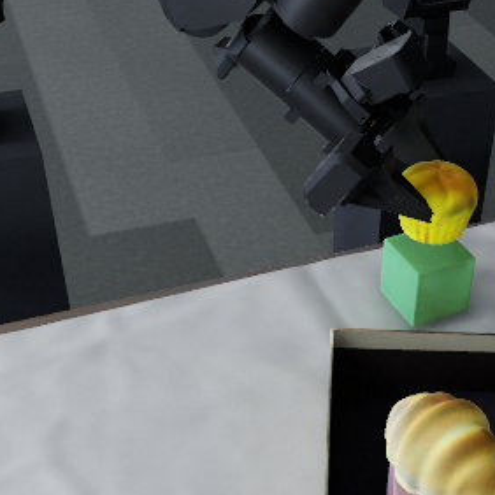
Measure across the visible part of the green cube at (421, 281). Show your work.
Actual size ≈ 8.2 cm
Opposite edges: (381, 276), (470, 288)
Apparent size = √((470 − 381)² + (288 − 276)²) = 90 px
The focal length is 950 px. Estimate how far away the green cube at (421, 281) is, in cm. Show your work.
Distance = focal length × actual size / apparent size = 950 × 8.2 / 90 = 86.6 cm
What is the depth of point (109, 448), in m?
0.713
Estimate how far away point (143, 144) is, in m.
2.533
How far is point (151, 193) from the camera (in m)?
2.352
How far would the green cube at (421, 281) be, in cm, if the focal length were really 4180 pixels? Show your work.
Distance = focal length × actual size / apparent size = 4180 × 8.2 / 90 = 380.8 cm
